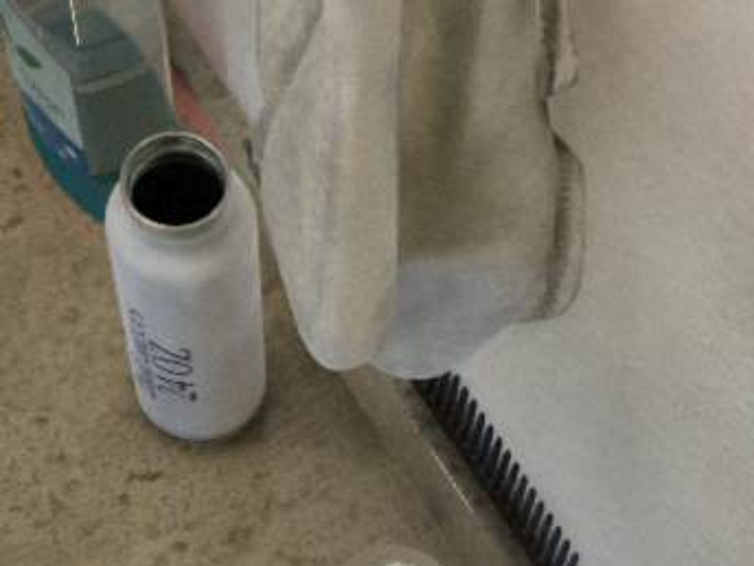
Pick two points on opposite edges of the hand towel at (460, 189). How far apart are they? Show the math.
Actual size ~ 13.0 cm
Edge pixels: (261, 189), (585, 189)
Size in pixels = 585 - 261 = 324 px
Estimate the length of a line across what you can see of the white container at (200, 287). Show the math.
Actual size ~ 7.1 cm
Edge pixels: (118, 292), (260, 284)
Size in pixels = sqrt((260 - 118)**2 + (292 - 284)**2) = 142 px
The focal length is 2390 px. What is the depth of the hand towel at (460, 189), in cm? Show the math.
Depth = focal length * actual size / size in pixels = 2390 * 13.0 / 324 = 95.9 cm
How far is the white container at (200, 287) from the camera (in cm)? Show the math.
Depth = focal length * actual size / size in pixels = 2390 * 7.1 / 142 = 119.5 cm
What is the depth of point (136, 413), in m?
1.349
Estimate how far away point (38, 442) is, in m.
1.338
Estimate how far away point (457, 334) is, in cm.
104.5
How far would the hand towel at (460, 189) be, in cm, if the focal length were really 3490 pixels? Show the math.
Depth = focal length * actual size / size in pixels = 3490 * 13.0 / 324 = 140.0 cm
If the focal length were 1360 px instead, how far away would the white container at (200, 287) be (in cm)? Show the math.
Depth = focal length * actual size / size in pixels = 1360 * 7.1 / 142 = 68.0 cm
